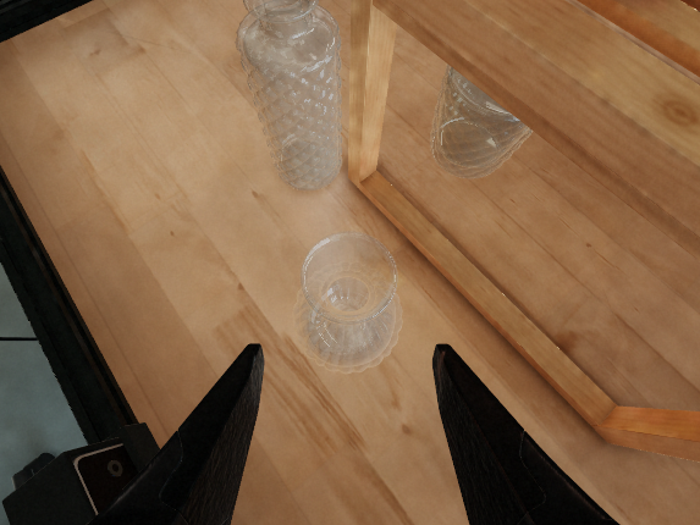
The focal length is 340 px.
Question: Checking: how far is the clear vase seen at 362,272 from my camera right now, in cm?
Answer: 15.3 centimetres

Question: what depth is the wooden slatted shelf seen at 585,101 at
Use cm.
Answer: 9.9 centimetres

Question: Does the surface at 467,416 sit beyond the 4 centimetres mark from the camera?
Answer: yep

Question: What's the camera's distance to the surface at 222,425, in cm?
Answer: 8.3 centimetres

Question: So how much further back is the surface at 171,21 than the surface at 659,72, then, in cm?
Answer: 24.4 centimetres

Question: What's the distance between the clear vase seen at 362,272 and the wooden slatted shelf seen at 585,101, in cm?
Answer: 9.6 centimetres

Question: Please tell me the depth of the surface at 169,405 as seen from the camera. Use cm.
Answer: 22.1 centimetres

